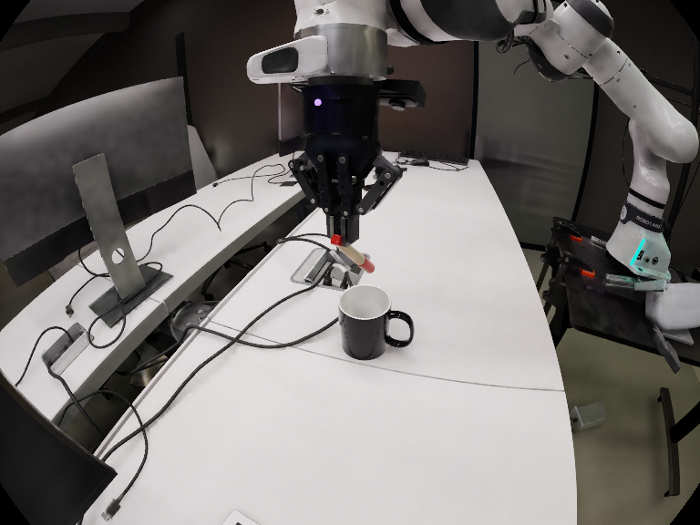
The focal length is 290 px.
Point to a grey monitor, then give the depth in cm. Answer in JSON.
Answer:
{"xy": [144, 157], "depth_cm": 55.2}

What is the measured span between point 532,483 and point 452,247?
0.609m

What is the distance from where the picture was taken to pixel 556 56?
328mm

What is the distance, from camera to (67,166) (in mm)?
385

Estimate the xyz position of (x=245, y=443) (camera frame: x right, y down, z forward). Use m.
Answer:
(-0.144, 0.249, 0.320)

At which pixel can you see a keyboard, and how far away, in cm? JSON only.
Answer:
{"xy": [425, 155], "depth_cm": 172.0}

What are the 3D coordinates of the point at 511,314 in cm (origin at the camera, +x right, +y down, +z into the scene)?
(33.0, 10.7, 51.1)

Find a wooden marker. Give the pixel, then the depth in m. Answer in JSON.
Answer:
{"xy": [350, 253], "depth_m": 0.342}

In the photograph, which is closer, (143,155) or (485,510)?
(485,510)

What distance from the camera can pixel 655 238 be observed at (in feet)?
1.293

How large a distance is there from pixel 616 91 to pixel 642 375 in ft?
5.381

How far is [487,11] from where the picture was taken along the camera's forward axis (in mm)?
144

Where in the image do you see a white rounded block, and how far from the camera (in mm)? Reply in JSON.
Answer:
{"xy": [667, 319], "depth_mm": 315}

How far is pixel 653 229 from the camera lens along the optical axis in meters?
0.389

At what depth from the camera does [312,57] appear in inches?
7.44

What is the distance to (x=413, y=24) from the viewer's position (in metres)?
0.200

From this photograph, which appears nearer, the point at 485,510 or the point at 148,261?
the point at 485,510

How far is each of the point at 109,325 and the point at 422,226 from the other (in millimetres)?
907

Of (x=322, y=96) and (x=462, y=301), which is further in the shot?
(x=462, y=301)

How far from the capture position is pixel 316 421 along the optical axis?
35.5 centimetres

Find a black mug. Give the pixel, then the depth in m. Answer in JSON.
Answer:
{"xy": [363, 335], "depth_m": 0.412}

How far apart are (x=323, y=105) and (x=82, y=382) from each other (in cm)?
63.8
